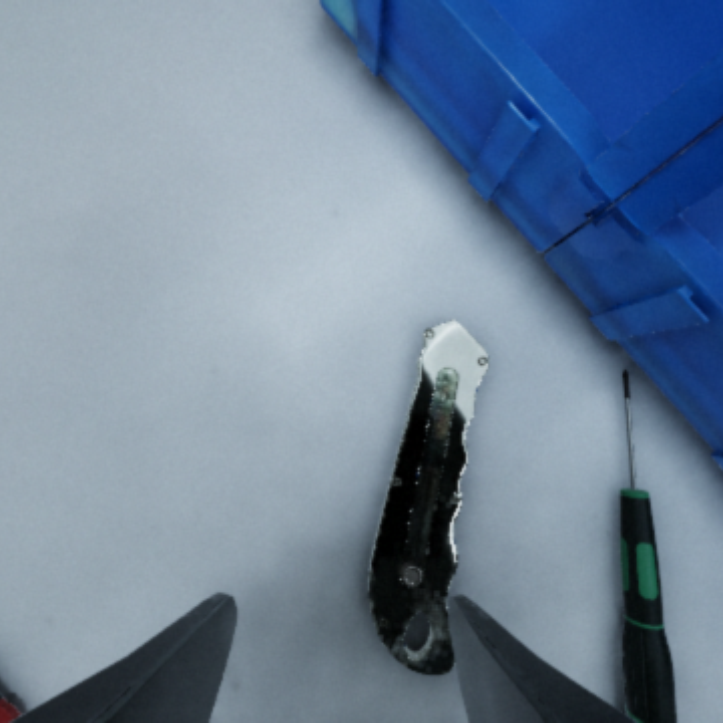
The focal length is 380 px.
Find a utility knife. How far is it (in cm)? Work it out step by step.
Position in the image: (426, 571)
Edge pixels: (406, 666), (446, 321)
Size in pixels = √((446 - 406)² + (666 - 321)²) = 347 px
Real size ≈ 14.0 cm
Distance = focal length × real size / size in pixels = 380 × 14.0 / 347 = 15.3 cm
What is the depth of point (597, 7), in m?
0.175
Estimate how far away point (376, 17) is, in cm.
14.4
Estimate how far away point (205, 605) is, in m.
0.102
